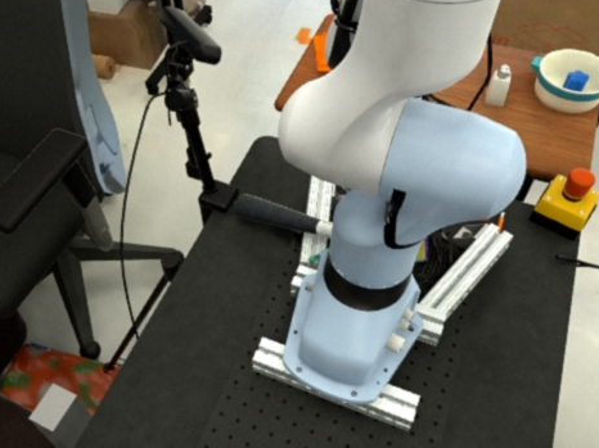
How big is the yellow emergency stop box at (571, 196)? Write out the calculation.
Physical size ≈ 11.6 cm
Edge pixels: (551, 230), (587, 170)
Size in the image = √((587 - 551)² + (230 - 170)²) = 70 px
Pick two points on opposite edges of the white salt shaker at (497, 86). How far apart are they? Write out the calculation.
Physical size ≈ 8.2 cm
Edge pixels: (492, 105), (504, 65)
Size in the image = √((504 - 492)² + (105 - 65)²) = 42 px
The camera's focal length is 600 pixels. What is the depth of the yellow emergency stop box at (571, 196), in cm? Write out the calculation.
Distance from the camera = focal length × physical size / size in the image = 600 × 11.6 / 70 = 99.4 cm
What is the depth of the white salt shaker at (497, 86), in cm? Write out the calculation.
Distance from the camera = focal length × physical size / size in the image = 600 × 8.2 / 42 = 117.1 cm
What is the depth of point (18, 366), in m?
1.641
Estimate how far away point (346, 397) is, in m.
0.808
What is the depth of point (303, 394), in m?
0.869
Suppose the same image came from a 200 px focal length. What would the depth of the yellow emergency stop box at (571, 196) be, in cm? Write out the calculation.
Distance from the camera = focal length × physical size / size in the image = 200 × 11.6 / 70 = 33.1 cm
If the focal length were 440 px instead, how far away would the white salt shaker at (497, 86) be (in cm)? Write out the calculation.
Distance from the camera = focal length × physical size / size in the image = 440 × 8.2 / 42 = 85.9 cm
